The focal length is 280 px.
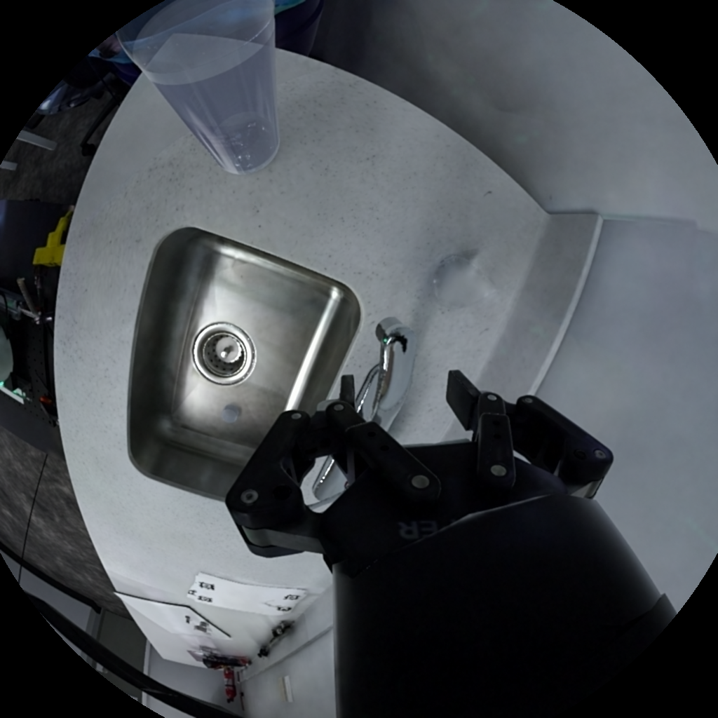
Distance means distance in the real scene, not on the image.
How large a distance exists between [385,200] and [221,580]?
81.0 centimetres

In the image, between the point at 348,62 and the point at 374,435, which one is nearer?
the point at 374,435

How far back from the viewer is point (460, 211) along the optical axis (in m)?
0.31

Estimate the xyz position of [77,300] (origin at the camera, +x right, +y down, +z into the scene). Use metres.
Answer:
(-0.361, -0.075, 0.225)

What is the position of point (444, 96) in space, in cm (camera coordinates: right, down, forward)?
(17.3, -53.3, 37.5)

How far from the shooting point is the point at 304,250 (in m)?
0.29

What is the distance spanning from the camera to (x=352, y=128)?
244 mm

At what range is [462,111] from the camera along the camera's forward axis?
0.36m

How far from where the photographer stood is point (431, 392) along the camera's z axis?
0.39m

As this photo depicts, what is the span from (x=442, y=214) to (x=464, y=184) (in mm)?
57

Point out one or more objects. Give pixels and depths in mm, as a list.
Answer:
- white paper sheet (271,597): 525 mm
- metal sink drain strainer (223,348): 475 mm
- white board (174,617): 516 mm
- chrome tap (388,385): 200 mm

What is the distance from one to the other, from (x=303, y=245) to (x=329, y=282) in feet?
0.52

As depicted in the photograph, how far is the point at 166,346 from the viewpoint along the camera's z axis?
400 mm

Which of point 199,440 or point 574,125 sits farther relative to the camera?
point 199,440

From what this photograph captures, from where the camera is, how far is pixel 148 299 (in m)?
0.28

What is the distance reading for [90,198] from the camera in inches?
7.41

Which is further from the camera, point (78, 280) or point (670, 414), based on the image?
point (78, 280)

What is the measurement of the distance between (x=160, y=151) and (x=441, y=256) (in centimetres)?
36.7
